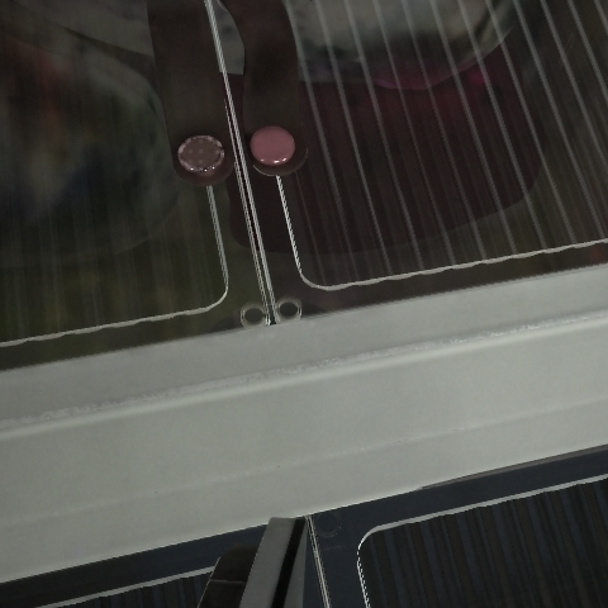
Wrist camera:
Does aligning the hand with pixel <124, 433> involve moving right?
No.
how much further forward from fingertips to pixel <408, 389>
Give it in centimetres. Just the number.
10.3
Depth to pixel <124, 433>, please. Give it in centimetres. Just the number.
24.9
To center pixel <175, 407> on the gripper's axis, what sideways and vertical motion is required in centimetres?
left 9.1; up 0.1
What's the z-distance of pixel <175, 407> from the camera in centimetres? Just the number.
25.4
Is my end effector aligned on pixel <408, 389> inside 0.9 cm?
No.
